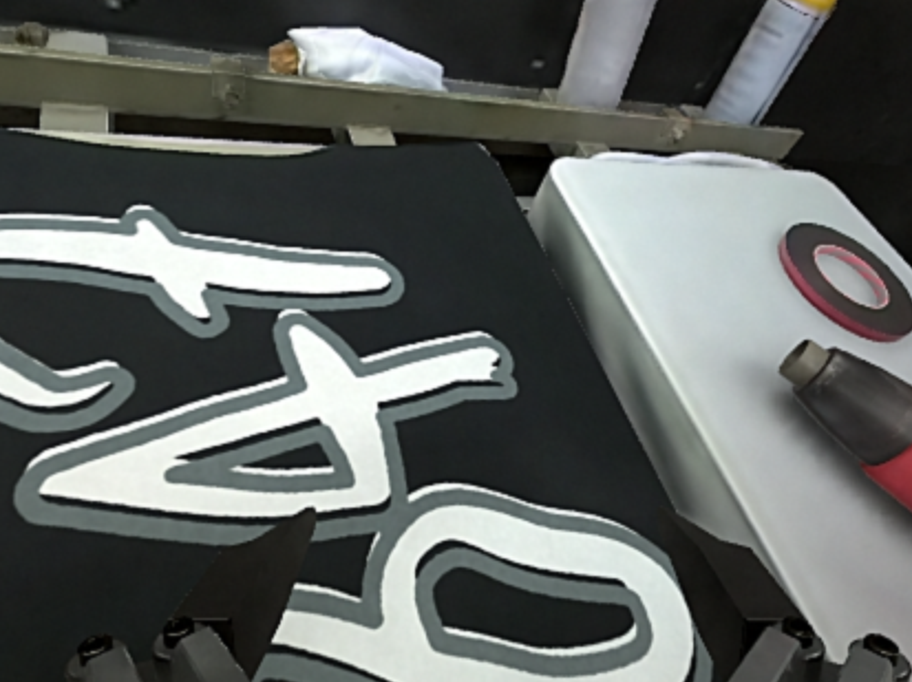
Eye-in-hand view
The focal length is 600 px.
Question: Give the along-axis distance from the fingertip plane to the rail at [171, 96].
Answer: 292 mm.

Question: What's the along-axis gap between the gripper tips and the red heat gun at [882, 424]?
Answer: 188 mm.

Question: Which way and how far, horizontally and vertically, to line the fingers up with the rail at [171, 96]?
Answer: Left 233 mm, then up 165 mm.

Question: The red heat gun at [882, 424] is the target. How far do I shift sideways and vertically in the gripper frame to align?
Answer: Right 255 mm, then down 52 mm.

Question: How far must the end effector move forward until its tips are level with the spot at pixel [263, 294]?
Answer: 173 mm.

